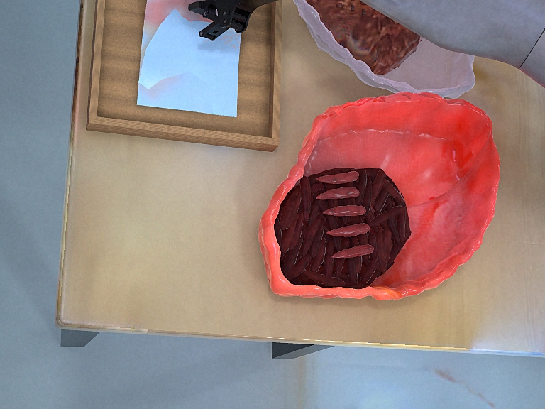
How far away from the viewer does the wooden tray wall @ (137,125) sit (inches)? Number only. 42.0
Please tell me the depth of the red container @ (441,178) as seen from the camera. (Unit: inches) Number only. 46.7
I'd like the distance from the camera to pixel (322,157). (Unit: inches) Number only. 45.1
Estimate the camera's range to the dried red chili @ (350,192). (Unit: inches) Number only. 43.7
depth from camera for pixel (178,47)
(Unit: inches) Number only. 43.8
